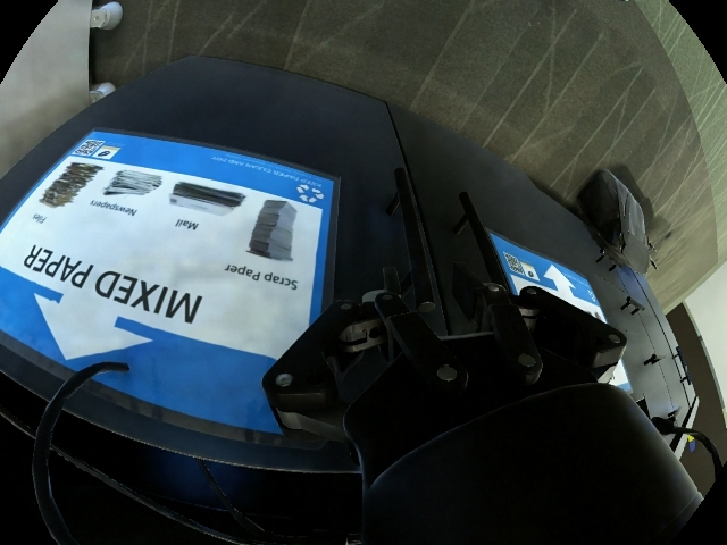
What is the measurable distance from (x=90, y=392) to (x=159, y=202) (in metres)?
0.138

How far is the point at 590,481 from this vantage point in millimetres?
20

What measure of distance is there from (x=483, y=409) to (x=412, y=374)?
0.025 meters

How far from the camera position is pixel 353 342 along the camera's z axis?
0.124 m

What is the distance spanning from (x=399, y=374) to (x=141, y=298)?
14.2 cm

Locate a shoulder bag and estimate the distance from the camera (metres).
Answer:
(601, 200), 0.658 metres

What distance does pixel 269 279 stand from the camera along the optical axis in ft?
0.542

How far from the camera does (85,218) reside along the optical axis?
0.128m

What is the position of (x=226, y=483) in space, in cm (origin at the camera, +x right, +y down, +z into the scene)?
(-32.1, 49.4, 47.5)

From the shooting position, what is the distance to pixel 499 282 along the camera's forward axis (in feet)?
0.677

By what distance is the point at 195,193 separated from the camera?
0.597ft

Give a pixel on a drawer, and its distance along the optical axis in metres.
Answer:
(625, 312), 0.448 metres

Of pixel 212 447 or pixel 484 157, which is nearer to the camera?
pixel 212 447

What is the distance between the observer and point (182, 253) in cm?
15.0

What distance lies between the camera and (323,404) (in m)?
0.077

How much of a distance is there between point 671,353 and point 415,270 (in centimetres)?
121.6

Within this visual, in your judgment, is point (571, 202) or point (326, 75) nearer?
point (326, 75)

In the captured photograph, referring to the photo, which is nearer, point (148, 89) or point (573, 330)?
point (573, 330)

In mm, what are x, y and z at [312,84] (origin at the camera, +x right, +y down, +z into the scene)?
(-98, -365, 458)
